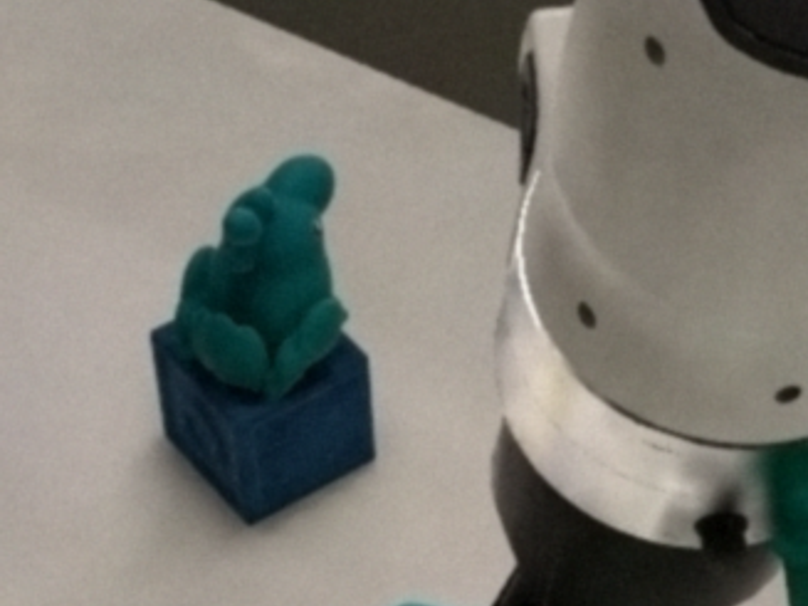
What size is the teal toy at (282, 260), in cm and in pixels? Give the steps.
Physical span ≈ 8.0 cm
Endpoints: (223, 380), (330, 165)
Span in the image = √((330 - 223)² + (380 - 165)²) = 240 px
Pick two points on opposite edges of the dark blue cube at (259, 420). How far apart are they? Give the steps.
Physical span ≈ 7.7 cm
Endpoints: (163, 427), (372, 412)
Span in the image = √((372 - 163)² + (427 - 412)²) = 210 px
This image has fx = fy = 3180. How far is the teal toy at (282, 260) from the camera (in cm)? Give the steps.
Depth = focal length · physical span / span in the image = 3180 · 8.0 / 240 = 106.0 cm
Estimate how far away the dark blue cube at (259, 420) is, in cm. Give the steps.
Depth = focal length · physical span / span in the image = 3180 · 7.7 / 210 = 116.6 cm
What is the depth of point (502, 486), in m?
0.728
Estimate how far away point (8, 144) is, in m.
1.214
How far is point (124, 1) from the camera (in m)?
1.268
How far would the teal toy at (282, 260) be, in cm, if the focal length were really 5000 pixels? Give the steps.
Depth = focal length · physical span / span in the image = 5000 · 8.0 / 240 = 166.7 cm
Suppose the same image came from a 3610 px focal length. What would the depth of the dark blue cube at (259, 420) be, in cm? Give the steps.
Depth = focal length · physical span / span in the image = 3610 · 7.7 / 210 = 132.4 cm
